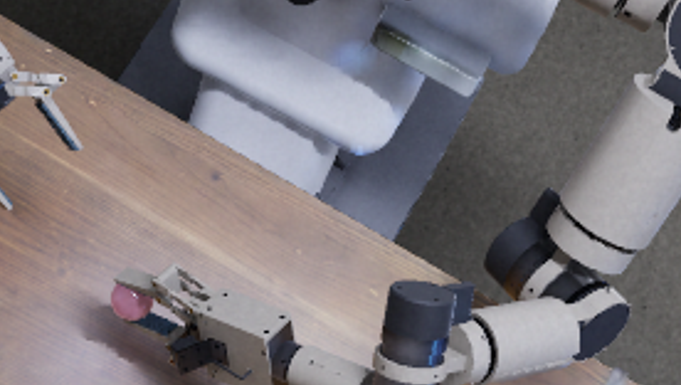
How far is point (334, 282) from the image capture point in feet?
4.818

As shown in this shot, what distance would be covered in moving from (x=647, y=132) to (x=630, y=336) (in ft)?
4.125

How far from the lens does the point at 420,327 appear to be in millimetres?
1126

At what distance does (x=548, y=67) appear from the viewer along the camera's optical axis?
2.604 m

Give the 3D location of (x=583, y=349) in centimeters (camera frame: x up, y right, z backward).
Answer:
(-15.2, 23.6, -132.5)

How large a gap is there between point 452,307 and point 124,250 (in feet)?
1.465

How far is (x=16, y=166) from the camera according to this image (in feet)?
4.805

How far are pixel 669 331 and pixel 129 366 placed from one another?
51.95 inches

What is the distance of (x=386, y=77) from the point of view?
5.626 ft

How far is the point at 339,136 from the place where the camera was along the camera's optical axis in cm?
177.5

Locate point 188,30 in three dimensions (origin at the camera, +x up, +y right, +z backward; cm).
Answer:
(20.4, -19.2, -176.8)

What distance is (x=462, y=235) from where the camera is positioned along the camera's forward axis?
245.6 cm

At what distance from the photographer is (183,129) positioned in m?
1.507

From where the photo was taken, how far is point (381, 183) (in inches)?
84.61

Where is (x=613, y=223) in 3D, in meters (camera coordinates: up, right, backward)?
(-0.029, 0.252, -1.272)
